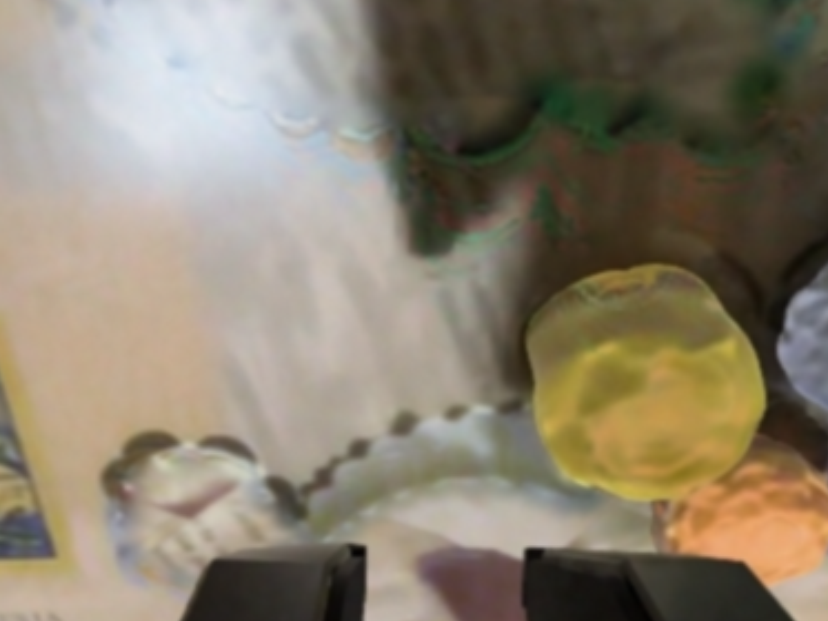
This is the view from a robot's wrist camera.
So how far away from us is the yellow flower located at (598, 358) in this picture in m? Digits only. 0.107
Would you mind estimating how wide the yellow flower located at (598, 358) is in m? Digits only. 0.028
